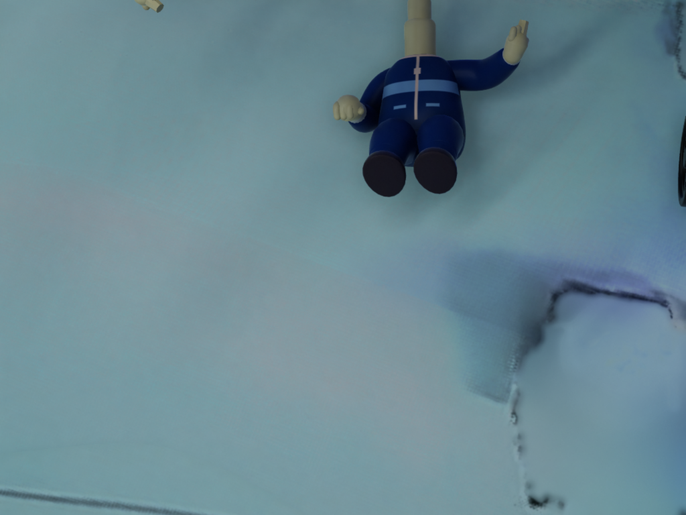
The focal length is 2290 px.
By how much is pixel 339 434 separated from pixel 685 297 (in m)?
0.098

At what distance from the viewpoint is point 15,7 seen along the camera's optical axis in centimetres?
63.2

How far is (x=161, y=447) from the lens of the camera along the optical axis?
0.587m

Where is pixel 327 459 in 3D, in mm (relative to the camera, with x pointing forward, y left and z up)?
(586, 4, -52)

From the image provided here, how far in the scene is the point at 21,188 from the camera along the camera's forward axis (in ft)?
2.010

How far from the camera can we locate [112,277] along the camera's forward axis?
60.3 centimetres

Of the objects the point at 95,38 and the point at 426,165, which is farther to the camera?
the point at 95,38

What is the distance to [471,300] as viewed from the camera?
60.0 cm

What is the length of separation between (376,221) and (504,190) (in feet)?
0.116

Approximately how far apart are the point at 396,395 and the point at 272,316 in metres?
0.039

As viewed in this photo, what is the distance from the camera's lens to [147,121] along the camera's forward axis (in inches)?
24.38

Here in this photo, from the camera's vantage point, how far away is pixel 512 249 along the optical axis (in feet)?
1.986

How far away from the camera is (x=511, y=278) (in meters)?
0.602

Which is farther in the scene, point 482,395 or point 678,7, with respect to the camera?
point 678,7

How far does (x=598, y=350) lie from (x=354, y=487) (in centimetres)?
7.3

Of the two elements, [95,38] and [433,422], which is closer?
[433,422]

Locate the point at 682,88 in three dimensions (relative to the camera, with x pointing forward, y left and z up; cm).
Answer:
(62.1, -9.2, 4.6)

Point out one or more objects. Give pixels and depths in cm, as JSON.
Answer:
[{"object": "blue figurine", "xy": [431, 98], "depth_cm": 60.1}]
